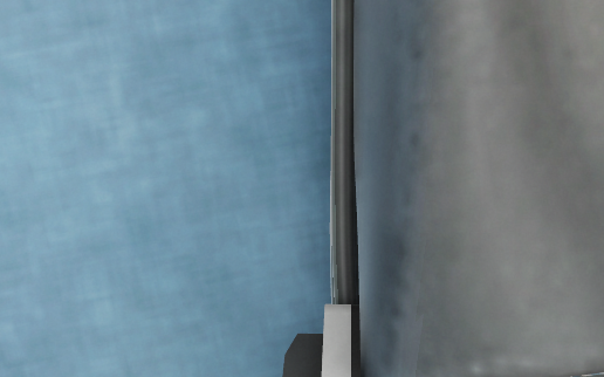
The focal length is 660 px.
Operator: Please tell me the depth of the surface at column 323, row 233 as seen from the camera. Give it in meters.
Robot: 0.167 m
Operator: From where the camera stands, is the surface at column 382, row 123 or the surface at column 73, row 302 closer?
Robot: The surface at column 382, row 123
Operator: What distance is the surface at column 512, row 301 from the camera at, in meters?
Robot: 0.094 m
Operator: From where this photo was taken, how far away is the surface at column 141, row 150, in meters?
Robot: 0.163 m
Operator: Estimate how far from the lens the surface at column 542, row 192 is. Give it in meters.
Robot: 0.093 m
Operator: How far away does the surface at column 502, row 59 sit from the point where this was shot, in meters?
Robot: 0.095 m
